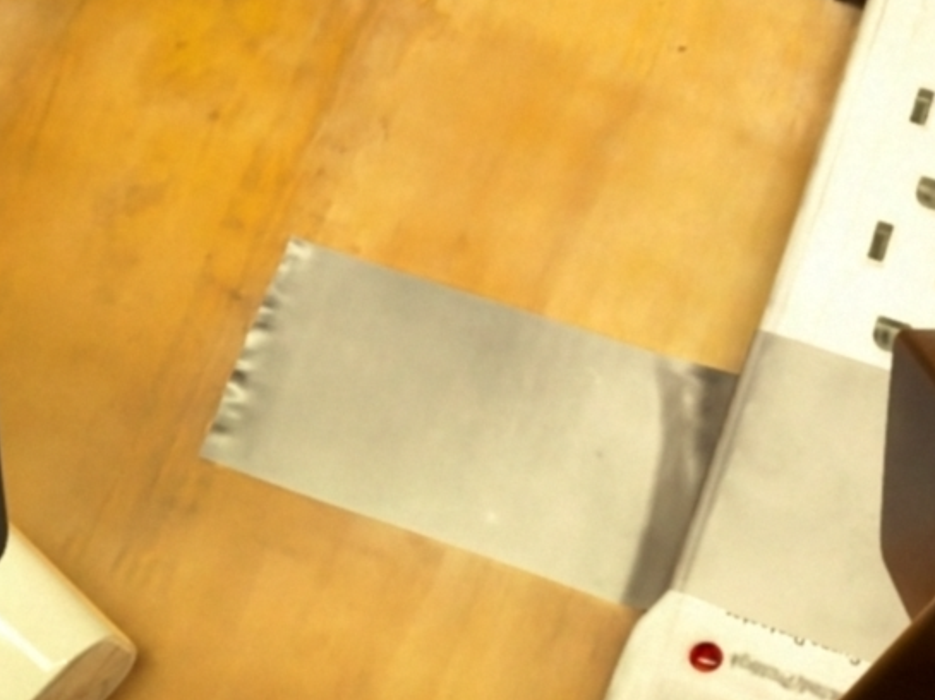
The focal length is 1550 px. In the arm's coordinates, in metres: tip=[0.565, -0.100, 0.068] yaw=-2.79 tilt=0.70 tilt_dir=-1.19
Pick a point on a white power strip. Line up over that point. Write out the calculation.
White power strip: pixel (889, 201)
Where the gripper would land: (513, 648)
Offset right in the image ≈ 0.066 m
Offset up in the image ≈ 0.073 m
Image right, in the arm's axes = (cos(yaw), sin(yaw)) = (cos(-2.79), sin(-2.79)) = (-0.939, -0.344)
Image up, in the arm's axes = (-sin(yaw), cos(yaw)) = (0.344, -0.939)
Move = offset right × image right + offset up × image up = 0.066 × (-0.939, -0.344) + 0.073 × (0.344, -0.939) = (-0.037, -0.091) m
Goal = tip + move = (0.565, -0.100) + (-0.037, -0.091) = (0.528, -0.191) m
Length of the move = √((-0.037)² + (-0.091)²) = 0.098 m
Already lined up (within 0.02 m)? 0.098 ≥ 0.02, so no
